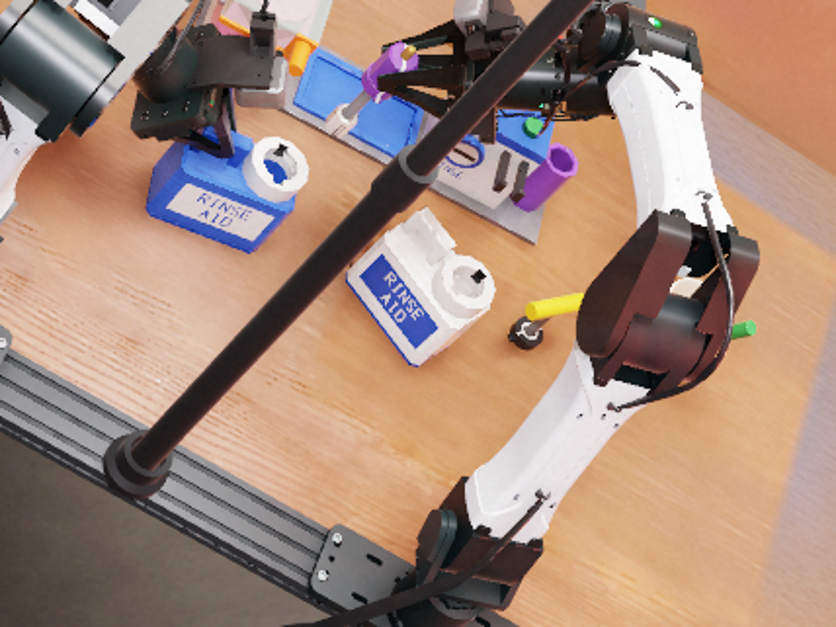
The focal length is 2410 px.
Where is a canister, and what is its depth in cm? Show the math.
Pixel: (254, 180)
Endpoints: (162, 157), (294, 207)
Size in pixels = √((294 - 162)² + (207 - 157)²) = 141 px
True size ≈ 12.6 cm
Depth = focal length · true size / size in pixels = 2410 · 12.6 / 141 = 215.4 cm
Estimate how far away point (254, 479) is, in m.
2.028
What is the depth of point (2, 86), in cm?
163.7
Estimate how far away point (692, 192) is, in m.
1.803
